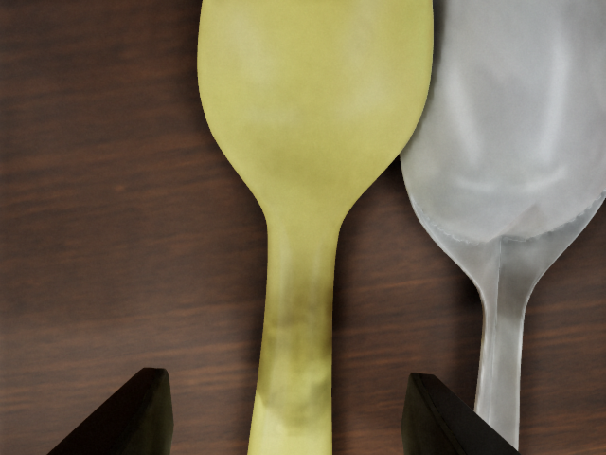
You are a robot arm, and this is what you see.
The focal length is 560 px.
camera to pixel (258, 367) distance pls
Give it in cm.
11.6 cm
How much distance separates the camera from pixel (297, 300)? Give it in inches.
3.9 in
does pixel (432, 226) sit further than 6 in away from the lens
No
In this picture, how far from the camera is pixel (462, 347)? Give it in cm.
11.5 cm
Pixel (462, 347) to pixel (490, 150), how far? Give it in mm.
49 mm
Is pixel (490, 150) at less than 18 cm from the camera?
Yes
